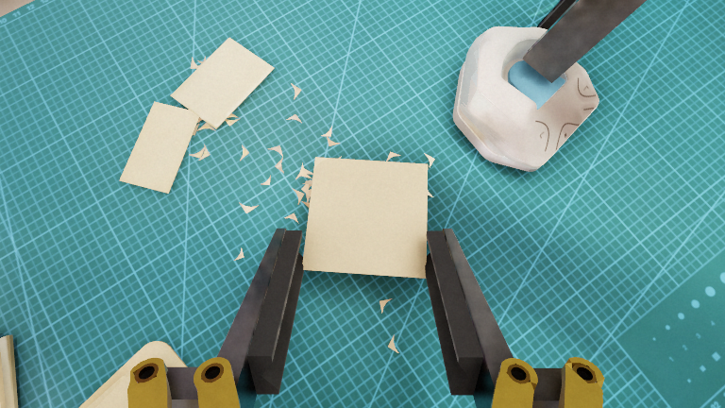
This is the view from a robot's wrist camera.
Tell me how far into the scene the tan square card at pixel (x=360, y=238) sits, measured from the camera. Roughly 7.0 in.
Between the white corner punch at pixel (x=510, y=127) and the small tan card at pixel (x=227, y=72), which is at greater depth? It's the small tan card.
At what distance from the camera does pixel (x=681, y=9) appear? Maybe 10.0 in.
